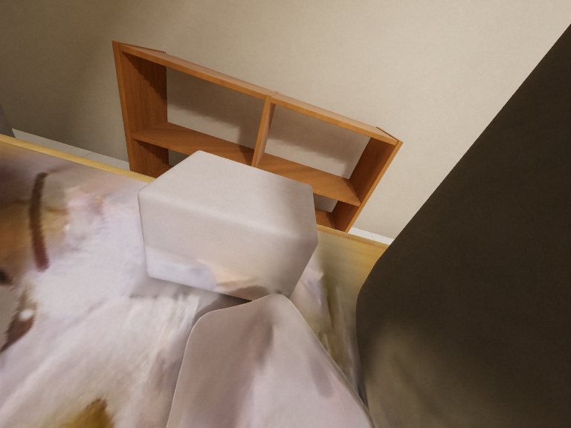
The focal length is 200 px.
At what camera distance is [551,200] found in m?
0.079

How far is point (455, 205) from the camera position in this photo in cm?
11.9

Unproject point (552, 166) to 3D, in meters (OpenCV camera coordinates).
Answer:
(0.107, -0.019, 0.082)

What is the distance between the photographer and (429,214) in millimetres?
139

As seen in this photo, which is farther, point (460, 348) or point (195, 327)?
point (195, 327)

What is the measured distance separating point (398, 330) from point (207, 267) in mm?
145

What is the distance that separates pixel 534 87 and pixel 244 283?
215 millimetres

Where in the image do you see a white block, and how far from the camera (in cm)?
(233, 236), 14.8 cm

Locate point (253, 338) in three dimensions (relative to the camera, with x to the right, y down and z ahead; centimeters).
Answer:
(-1.7, 6.8, 11.1)

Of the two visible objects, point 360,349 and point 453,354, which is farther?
point 360,349

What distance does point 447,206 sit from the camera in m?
0.125

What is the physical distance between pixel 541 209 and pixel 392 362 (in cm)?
11.0

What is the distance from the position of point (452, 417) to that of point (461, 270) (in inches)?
2.51

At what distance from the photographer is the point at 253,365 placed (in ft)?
0.313

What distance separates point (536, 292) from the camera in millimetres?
76

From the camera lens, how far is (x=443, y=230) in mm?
121

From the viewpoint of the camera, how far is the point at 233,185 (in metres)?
0.175

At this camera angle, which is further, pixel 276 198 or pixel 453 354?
pixel 276 198
